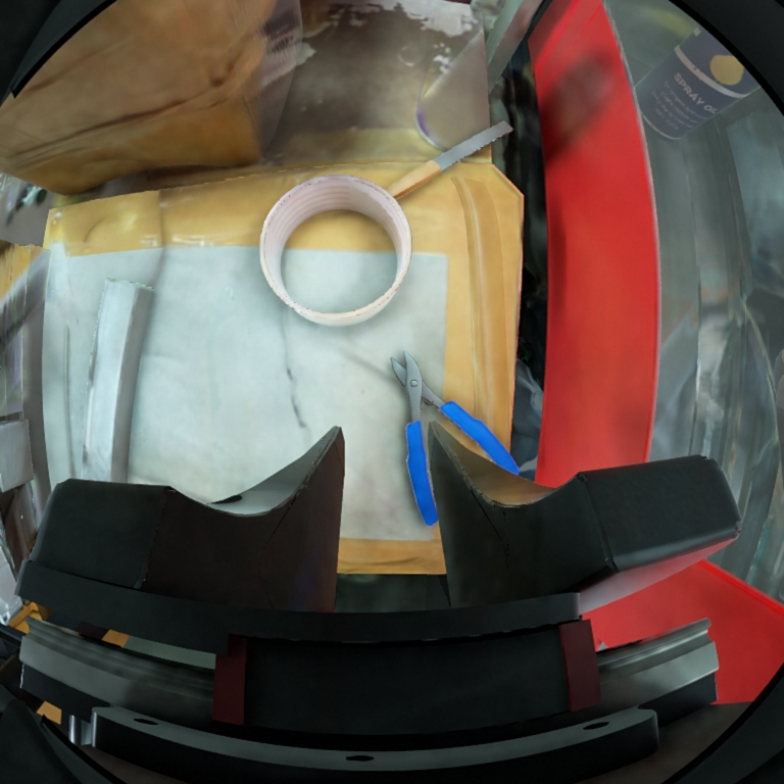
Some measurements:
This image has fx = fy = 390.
<question>how much further does the gripper need to advance to be level with the blue handled pliers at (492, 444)
Answer in cm.</question>
<answer>around 5.6cm</answer>
<question>Which one are the fingertips closer to: the tape roll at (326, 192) or the light grey block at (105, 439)?</question>
<answer>the tape roll</answer>
<question>Tell me whether the blue handled pliers sits left of the fingers. Return a boolean.</question>
<answer>false</answer>
<question>how far ahead along the gripper direction is the silver file
Answer in cm.</question>
<answer>around 18.1cm</answer>
<question>State the distance between the gripper fingertips and the point at (108, 138). Answer in cm.</question>
<answer>around 23.7cm</answer>
